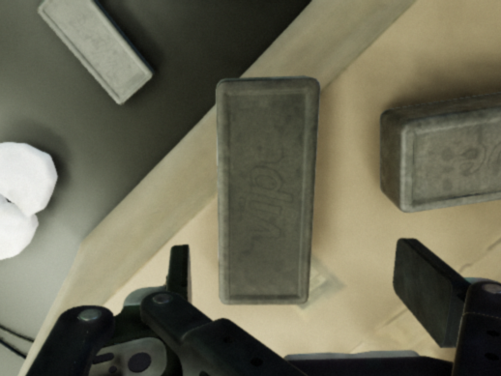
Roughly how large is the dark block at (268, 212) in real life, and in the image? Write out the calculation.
True size ≈ 12.4 cm
Edge pixels: (268, 77), (268, 305)
Apparent size = 305 - 77 = 228 px
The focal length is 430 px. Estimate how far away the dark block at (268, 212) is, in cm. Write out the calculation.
Depth = focal length × true size / apparent size = 430 × 12.4 / 228 = 23.4 cm
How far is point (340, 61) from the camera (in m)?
0.25
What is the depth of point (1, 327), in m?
0.61
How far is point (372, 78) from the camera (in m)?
0.23
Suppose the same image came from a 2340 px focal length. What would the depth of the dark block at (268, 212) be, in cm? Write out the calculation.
Depth = focal length × true size / apparent size = 2340 × 12.4 / 228 = 127.3 cm
